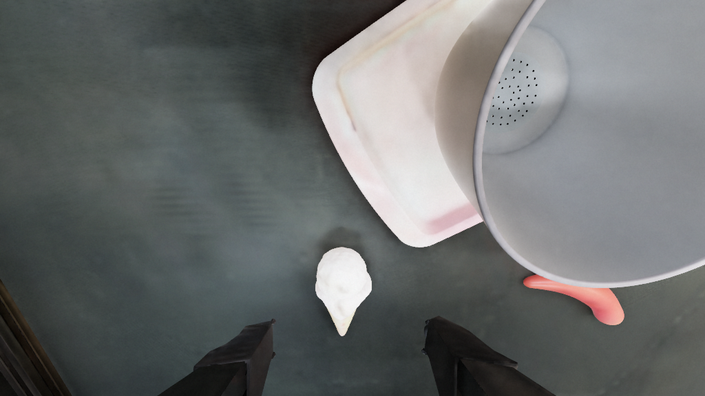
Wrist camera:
Looking at the spot at pixel column 562, row 239 and the spot at pixel column 218, row 148, the camera sits closer to the spot at pixel column 562, row 239.
The actual distance between the spot at pixel column 243, row 168 and the spot at pixel column 562, row 239 is close to 18.9 cm.
The spot at pixel column 427, row 36 and the spot at pixel column 509, row 225 differ in depth, and the closer of them is the spot at pixel column 509, row 225.
In this image, the depth of the spot at pixel column 478, row 372 is roughly 7.8 cm.
From the look of it, the spot at pixel column 349, row 166 is 20.1 cm from the camera.
